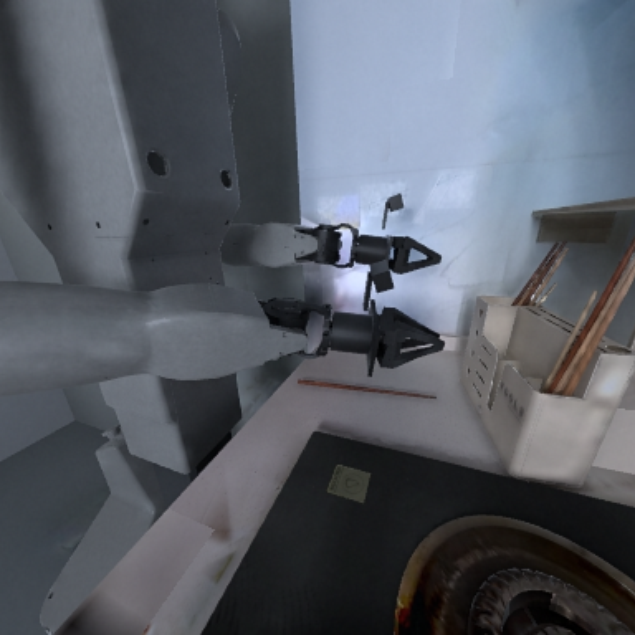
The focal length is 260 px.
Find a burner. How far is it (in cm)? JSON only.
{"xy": [561, 596], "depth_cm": 19.2}
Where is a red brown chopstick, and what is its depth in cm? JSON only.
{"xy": [574, 349], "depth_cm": 27.8}
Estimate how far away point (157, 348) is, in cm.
26.6
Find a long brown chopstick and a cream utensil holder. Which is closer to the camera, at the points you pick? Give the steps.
Long brown chopstick: at (619, 298), depth: about 24.1 cm
Cream utensil holder: at (496, 361), depth: about 37.3 cm
Depths: 24.1 < 37.3
Closer to the camera: long brown chopstick
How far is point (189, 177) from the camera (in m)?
0.351
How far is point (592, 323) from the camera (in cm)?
26.5
